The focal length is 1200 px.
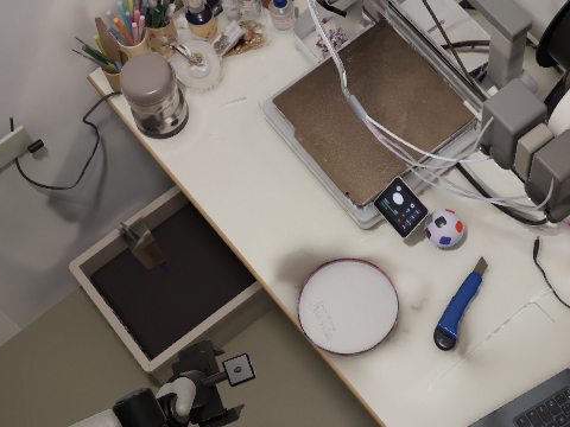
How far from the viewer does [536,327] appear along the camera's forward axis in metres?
2.018

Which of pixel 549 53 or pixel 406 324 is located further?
pixel 406 324

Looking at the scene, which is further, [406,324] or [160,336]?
[160,336]

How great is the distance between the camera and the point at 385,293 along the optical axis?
2.067 m

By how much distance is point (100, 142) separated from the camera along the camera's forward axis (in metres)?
2.514

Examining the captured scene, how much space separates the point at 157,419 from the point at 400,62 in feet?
2.645

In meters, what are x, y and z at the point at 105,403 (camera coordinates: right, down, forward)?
(-0.425, 0.450, 2.829)

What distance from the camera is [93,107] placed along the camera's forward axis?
229.1 centimetres

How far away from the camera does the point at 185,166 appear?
2.204 meters

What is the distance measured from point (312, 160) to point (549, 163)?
1.942 feet

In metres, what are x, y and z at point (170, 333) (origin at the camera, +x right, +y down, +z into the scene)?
(-0.259, 0.273, 2.712)

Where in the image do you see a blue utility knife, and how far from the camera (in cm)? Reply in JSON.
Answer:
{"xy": [454, 308], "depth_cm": 202.7}

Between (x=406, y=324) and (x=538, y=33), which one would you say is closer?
(x=406, y=324)

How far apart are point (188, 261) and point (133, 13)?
74.6 centimetres

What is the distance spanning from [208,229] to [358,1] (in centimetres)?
74.4

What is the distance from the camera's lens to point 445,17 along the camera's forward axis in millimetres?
2197

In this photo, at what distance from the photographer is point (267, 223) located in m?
2.143

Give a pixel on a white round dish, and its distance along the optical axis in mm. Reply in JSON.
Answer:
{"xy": [344, 319], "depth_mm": 2057}

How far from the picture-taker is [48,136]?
236.9 cm
